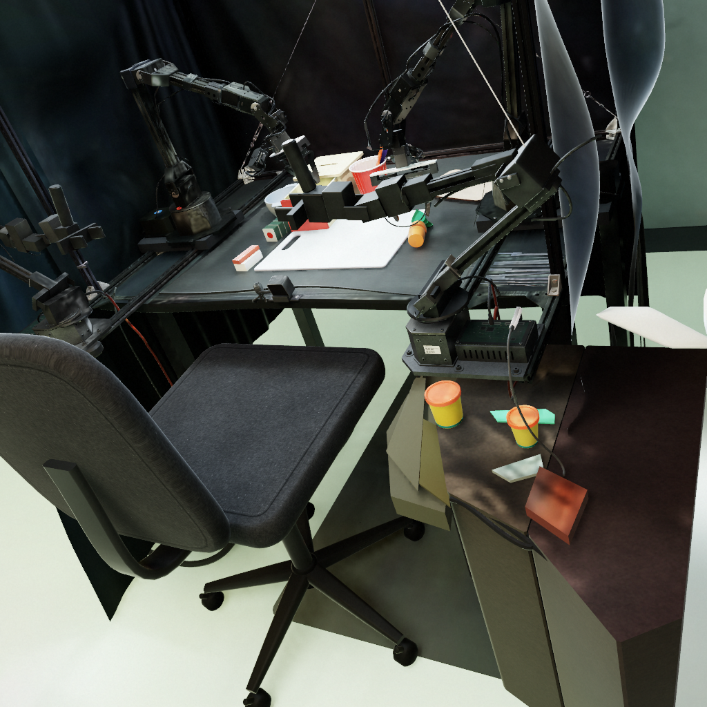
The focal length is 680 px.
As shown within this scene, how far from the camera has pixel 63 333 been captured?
60.76 inches

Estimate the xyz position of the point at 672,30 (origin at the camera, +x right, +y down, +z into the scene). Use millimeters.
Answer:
(1032, -1046, 2214)

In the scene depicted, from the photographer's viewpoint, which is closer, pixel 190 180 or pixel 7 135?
pixel 7 135

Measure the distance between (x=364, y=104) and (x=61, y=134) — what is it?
2.788ft

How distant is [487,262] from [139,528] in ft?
2.70

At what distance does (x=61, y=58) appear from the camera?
173.4 cm

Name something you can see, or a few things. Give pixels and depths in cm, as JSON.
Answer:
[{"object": "flat white slab", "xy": [648, 323], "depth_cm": 71.3}, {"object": "yellow tub", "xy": [438, 392], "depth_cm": 124.9}, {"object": "flat pale slab", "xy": [505, 471], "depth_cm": 112.3}]

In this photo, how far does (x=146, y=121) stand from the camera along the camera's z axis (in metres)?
1.78

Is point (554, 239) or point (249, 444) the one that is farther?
point (249, 444)

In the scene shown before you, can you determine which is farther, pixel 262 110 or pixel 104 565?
pixel 104 565

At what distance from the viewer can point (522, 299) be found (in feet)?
4.14

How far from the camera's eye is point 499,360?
106.4 centimetres

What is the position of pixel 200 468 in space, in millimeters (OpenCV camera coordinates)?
(-297, 223, 1328)

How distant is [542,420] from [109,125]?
1.51m

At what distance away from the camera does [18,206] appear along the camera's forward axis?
5.441 ft

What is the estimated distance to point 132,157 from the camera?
6.622 ft

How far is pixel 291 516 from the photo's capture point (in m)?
1.20

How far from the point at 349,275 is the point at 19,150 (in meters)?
0.83
